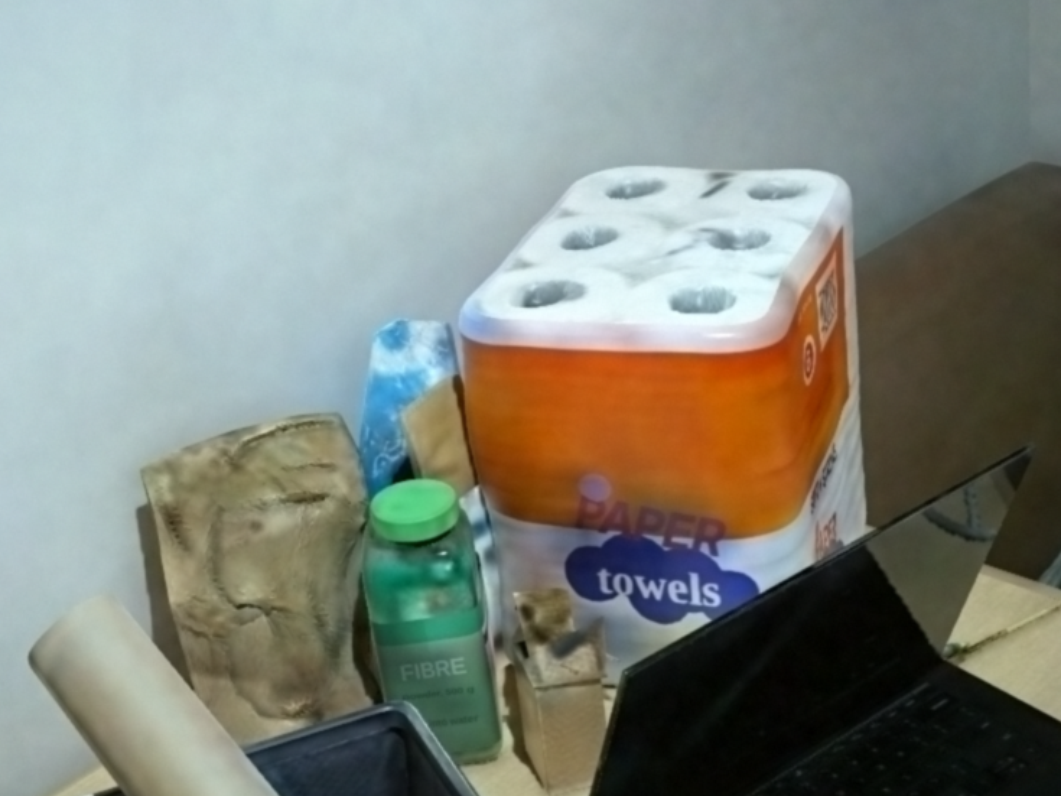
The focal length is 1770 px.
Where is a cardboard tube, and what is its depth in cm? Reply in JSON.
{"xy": [188, 790], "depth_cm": 66.2}
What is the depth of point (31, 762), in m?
1.292
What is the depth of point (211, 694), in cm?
128.8
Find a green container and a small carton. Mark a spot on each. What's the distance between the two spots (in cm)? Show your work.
Green container: pixel (443, 643), depth ≈ 122.0 cm
Small carton: pixel (569, 727), depth ≈ 120.3 cm
Difference across the image ≈ 10.1 cm
Depth difference = 122.0 - 120.3 = 1.7 cm
Straight-line distance = √(difference across the image² + depth difference²) = √(10.1² + 1.7²) = 10.2 cm
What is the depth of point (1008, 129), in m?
2.068
